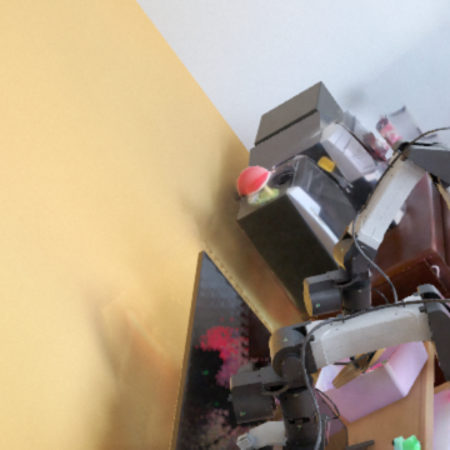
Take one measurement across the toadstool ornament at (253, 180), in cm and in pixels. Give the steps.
Real size ~ 9.1 cm
Edge pixels: (247, 167), (264, 203)
Apparent size = sqrt((264 - 247)**2 + (203 - 167)**2) = 40 px
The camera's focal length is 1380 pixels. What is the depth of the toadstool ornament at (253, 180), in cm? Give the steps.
Depth = focal length * real size / apparent size = 1380 * 9.1 / 40 = 313.9 cm
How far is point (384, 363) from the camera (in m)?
2.931
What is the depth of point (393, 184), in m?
2.611
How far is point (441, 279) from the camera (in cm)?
323.8
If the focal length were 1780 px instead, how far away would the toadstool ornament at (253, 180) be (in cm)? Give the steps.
Depth = focal length * real size / apparent size = 1780 * 9.1 / 40 = 404.9 cm
